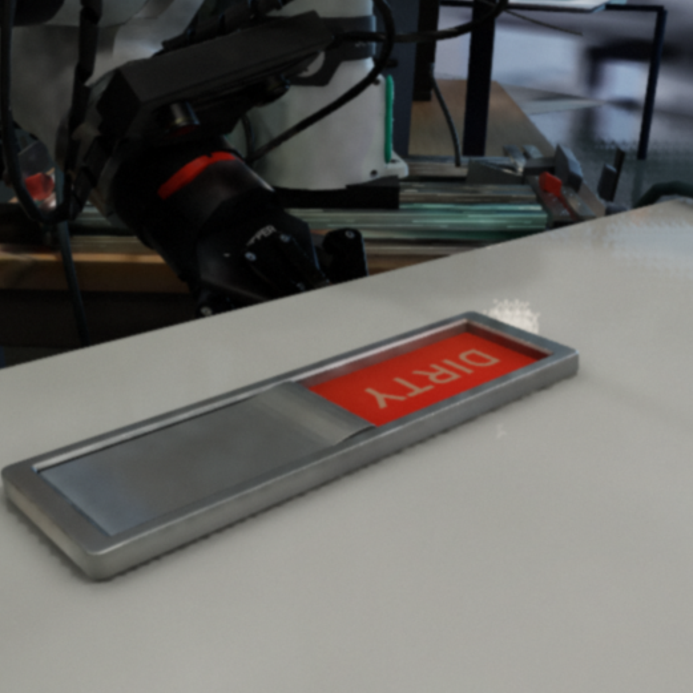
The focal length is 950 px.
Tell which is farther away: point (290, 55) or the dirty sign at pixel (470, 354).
point (290, 55)
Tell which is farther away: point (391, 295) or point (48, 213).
point (48, 213)
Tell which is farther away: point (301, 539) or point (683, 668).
point (301, 539)
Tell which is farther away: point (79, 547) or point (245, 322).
point (245, 322)
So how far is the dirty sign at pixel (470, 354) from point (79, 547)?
6.2 inches
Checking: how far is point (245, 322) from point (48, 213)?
6.9 inches
